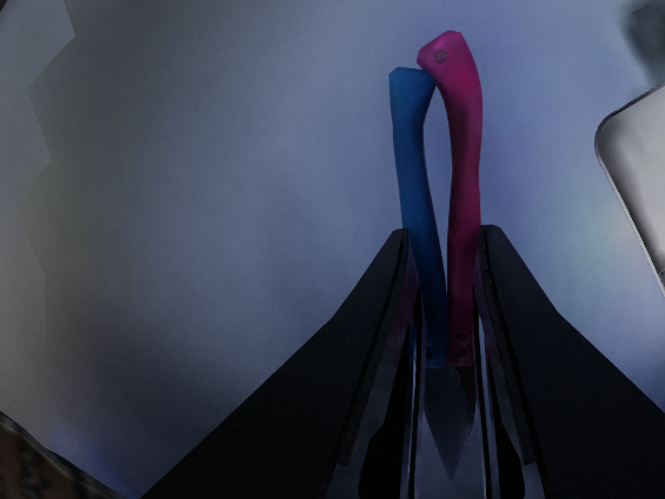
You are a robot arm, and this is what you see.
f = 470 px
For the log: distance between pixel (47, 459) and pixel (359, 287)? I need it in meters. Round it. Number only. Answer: 0.11
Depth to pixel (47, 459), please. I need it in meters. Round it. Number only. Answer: 0.11
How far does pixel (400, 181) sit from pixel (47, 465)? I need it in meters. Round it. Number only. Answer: 0.12
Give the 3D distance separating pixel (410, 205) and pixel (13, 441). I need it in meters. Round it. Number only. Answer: 0.13
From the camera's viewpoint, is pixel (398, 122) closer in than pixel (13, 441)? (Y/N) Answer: Y
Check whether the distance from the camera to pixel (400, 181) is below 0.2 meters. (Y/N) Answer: Y
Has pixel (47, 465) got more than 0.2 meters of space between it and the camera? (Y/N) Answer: N
